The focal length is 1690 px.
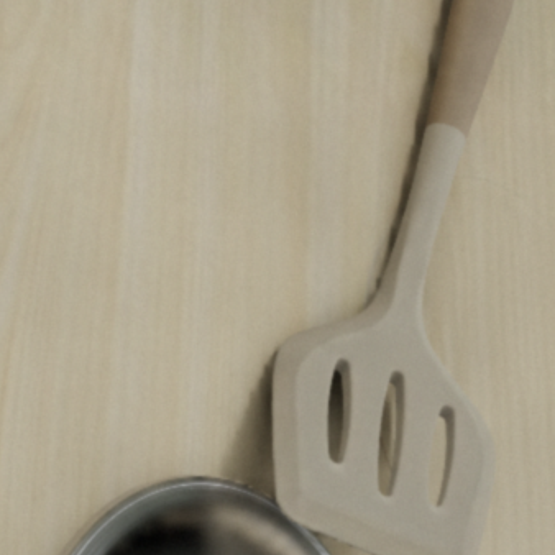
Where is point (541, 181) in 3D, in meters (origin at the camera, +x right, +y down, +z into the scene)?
(0.106, -0.039, 0.678)

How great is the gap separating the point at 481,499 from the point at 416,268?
9.7cm

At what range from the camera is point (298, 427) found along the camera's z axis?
0.504 meters

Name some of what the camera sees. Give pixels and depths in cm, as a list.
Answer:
- slotted spatula [426,547]: 49.1 cm

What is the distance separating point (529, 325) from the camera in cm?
64.7

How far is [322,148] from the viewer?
22.67 inches

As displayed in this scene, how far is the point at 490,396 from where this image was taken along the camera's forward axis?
24.28 inches

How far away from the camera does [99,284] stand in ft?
1.587

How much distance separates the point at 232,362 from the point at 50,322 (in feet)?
0.236

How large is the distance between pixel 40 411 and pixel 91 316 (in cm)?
3.5

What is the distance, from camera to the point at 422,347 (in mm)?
558

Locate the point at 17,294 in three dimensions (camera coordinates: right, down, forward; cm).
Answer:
(-7.1, 0.5, 46.0)

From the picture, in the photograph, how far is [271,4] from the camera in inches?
22.57

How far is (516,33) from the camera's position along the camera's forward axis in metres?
0.690

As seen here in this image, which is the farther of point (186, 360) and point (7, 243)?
point (186, 360)

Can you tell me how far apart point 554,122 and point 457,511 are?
0.239 meters
